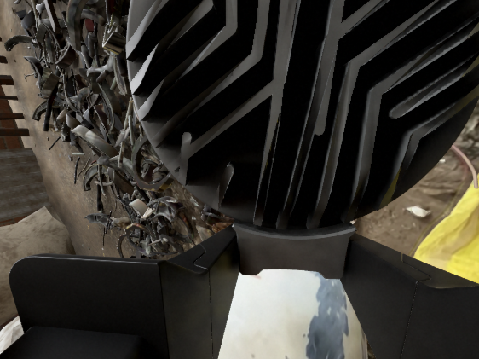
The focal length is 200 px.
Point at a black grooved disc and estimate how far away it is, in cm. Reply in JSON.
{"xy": [293, 58], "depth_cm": 6.9}
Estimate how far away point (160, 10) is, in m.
0.06
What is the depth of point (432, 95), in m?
0.06
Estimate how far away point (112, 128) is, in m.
0.55
